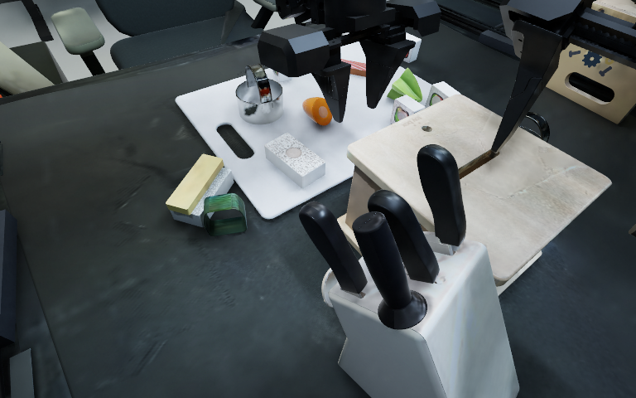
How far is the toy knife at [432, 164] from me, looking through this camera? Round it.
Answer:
16 cm
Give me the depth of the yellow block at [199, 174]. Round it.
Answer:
35 cm
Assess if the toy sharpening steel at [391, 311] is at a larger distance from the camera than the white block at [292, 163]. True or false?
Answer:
False
